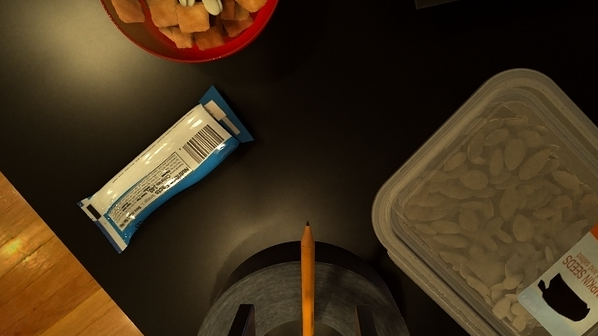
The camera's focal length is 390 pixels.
Query: Could you tell me how far apart the white blue snack wrapper at (x=127, y=211) and the pencil at (x=309, y=333) really are?
Result: about 6.3 in
Query: For this photo, is the surface at (x=107, y=125) or the surface at (x=569, y=307) closer to the camera?
Result: the surface at (x=569, y=307)
Query: Determine the distance from the surface at (x=287, y=133) to the surface at (x=107, y=125).
Result: about 5.5 in
Query: How far is the surface at (x=211, y=322) located from the surface at (x=360, y=111)?
Result: about 7.3 in
Query: Between the surface at (x=569, y=307) and the surface at (x=352, y=51), what's the distance?
Result: about 8.9 in
Query: What depth does the camera see the white blue snack wrapper at (x=127, y=211) at?
Result: about 11.6 in
